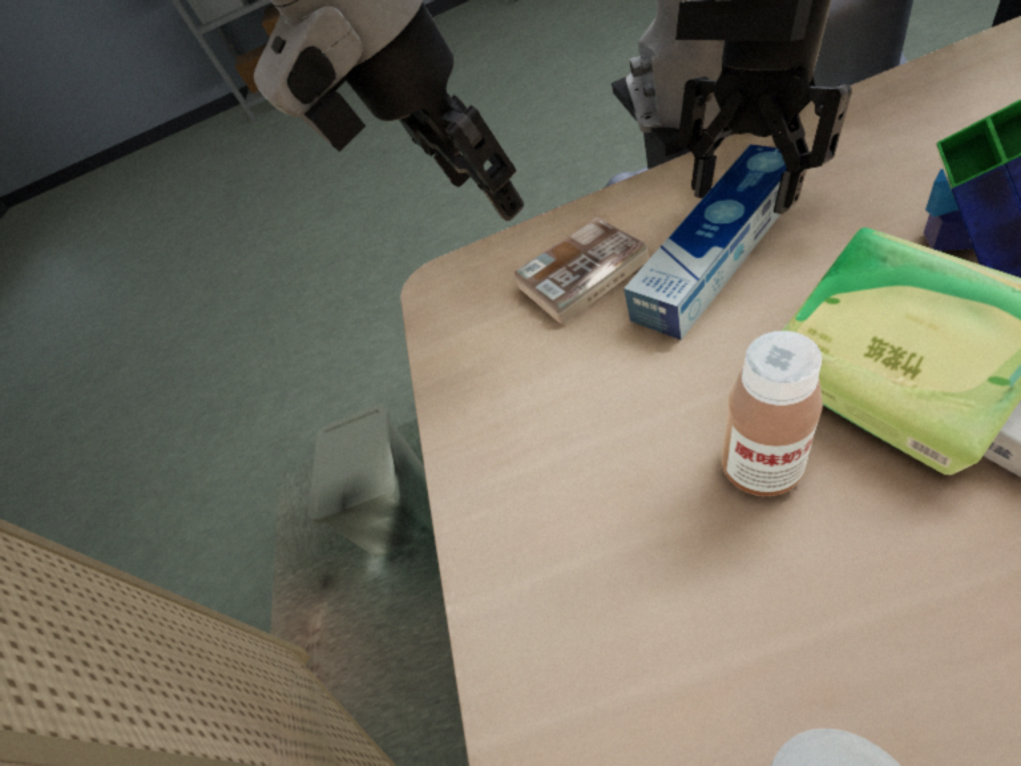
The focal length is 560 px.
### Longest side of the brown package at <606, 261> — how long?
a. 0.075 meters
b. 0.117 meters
b

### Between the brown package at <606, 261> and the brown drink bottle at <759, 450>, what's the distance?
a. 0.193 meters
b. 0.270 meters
b

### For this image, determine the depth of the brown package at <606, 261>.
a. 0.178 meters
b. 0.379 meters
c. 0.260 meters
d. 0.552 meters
d

